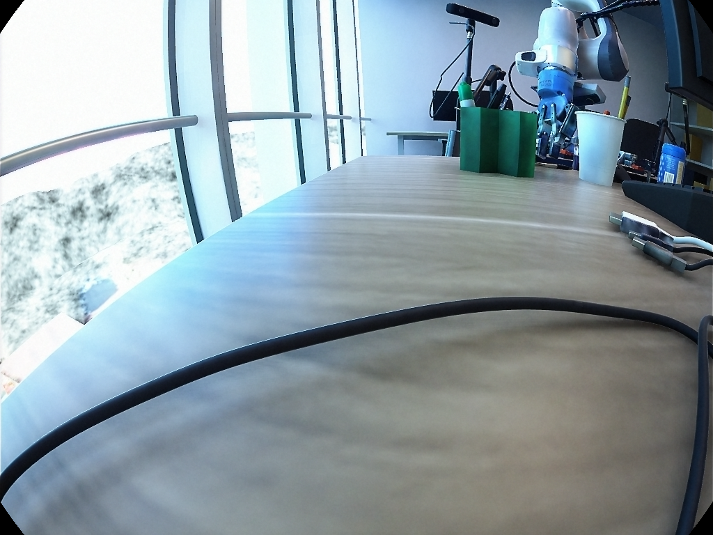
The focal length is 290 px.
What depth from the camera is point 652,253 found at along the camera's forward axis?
11.1 centimetres

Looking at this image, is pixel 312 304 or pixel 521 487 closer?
pixel 521 487

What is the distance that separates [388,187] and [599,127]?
0.34m

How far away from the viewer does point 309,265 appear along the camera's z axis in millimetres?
132

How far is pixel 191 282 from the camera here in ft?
0.40

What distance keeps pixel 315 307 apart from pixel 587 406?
91 mm

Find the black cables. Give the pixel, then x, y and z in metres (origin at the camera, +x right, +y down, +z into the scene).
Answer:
[269, 350], at (-0.021, 0.020, 0.067)

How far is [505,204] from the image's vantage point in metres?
0.21

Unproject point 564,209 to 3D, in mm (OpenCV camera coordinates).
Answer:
(175, -49, 201)

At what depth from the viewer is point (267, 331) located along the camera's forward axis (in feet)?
0.30

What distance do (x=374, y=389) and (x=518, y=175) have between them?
1.173ft

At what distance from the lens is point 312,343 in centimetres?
7.0

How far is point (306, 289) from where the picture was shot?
4.46 inches

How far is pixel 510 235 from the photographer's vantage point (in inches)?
5.99

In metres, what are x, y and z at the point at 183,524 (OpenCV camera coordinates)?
(-0.034, 0.050, 0.034)

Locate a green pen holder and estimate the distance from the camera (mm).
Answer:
[516, 131], 301 mm

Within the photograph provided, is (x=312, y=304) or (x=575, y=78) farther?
(x=575, y=78)

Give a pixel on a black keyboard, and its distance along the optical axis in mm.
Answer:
(659,194), 192 mm

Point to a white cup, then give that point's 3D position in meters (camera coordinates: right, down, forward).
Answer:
(602, 166), at (0.365, -0.149, 0.310)

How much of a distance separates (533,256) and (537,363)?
0.253 ft

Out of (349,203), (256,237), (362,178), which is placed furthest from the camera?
(362,178)

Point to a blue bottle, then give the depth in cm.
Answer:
(670,161), 29.5 cm
